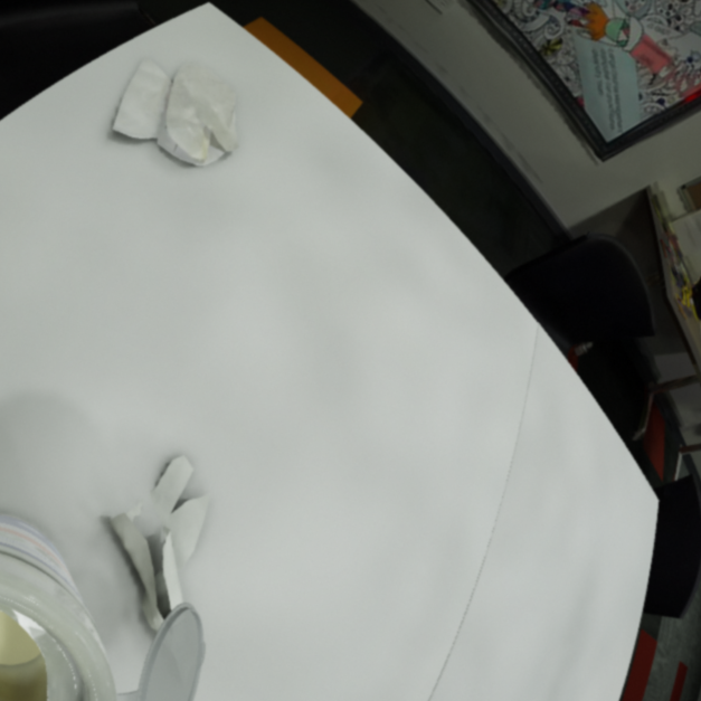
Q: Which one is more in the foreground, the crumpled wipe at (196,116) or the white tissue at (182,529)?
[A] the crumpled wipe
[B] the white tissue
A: B
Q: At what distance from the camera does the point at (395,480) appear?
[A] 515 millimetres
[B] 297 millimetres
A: A
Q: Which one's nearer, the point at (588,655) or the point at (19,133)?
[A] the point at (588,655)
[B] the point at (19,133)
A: B
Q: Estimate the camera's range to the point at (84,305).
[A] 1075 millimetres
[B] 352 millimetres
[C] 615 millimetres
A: B
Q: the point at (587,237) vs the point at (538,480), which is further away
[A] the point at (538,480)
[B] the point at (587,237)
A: B
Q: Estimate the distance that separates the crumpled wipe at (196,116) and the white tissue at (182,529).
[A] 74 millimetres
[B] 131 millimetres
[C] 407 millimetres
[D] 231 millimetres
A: C
